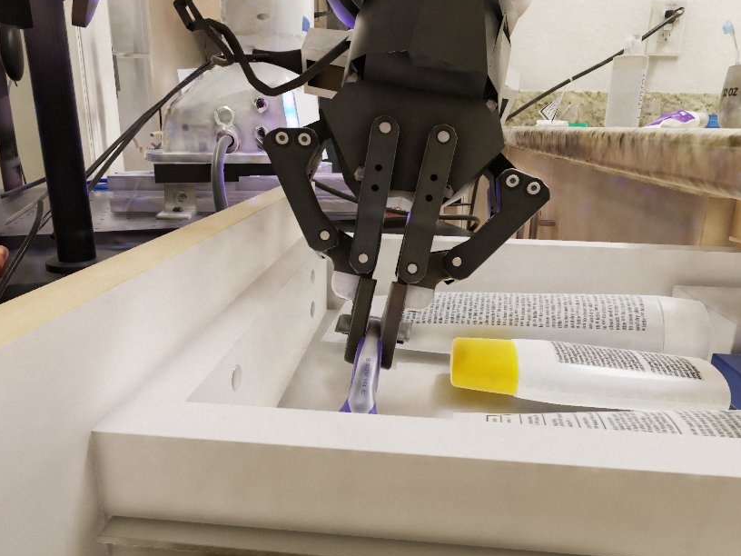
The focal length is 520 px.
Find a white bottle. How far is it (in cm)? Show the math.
Pixel: (555, 369)
Opposite edges: (517, 368), (730, 390)
Apparent size = √((730 - 517)² + (390 - 368)²) = 214 px
True size ≈ 8.7 cm
Distance = focal length · true size / apparent size = 520 · 8.7 / 214 = 21.1 cm
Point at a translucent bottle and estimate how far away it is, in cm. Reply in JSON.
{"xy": [625, 83], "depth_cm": 94.1}
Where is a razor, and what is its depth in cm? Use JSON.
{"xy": [365, 382], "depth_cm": 19.6}
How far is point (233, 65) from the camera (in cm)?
59.5
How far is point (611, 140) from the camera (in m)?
0.441
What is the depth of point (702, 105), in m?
1.106
